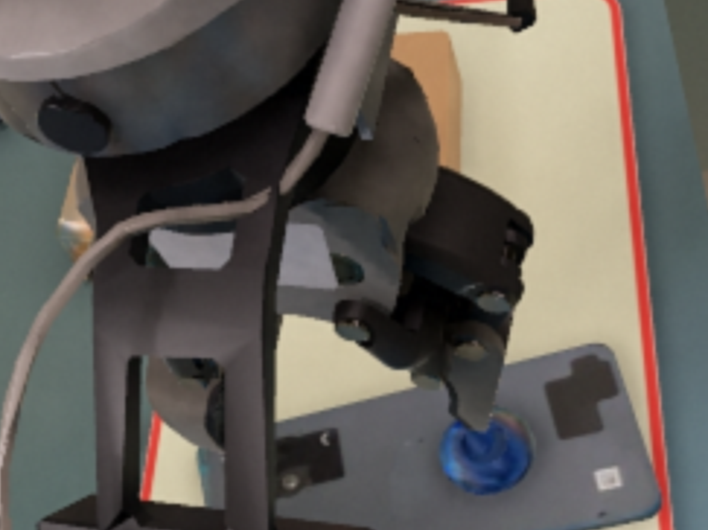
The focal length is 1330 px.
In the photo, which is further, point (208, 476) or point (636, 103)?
point (636, 103)

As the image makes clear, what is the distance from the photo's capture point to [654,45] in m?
0.63

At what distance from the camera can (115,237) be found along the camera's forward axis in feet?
0.68

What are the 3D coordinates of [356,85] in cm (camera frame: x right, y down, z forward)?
(0.0, -2.9, 21.9)

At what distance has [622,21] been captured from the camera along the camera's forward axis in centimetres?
64.2

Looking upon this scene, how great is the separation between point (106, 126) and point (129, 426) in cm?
5.3

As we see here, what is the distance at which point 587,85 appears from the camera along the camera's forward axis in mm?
621

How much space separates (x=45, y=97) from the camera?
0.21 m

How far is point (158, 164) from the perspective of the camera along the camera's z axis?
0.759 ft

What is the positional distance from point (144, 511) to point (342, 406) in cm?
30.3

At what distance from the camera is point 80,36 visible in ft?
0.65

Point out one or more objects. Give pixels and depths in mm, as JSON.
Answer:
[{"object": "small blue cap", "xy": [479, 452], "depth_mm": 502}]

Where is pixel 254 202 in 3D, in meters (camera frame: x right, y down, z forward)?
(-0.017, -0.010, 0.220)

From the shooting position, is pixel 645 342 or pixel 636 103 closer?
pixel 645 342

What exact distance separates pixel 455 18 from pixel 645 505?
0.867ft

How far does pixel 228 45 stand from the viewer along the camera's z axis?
210mm

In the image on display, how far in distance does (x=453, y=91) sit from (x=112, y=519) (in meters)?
0.41
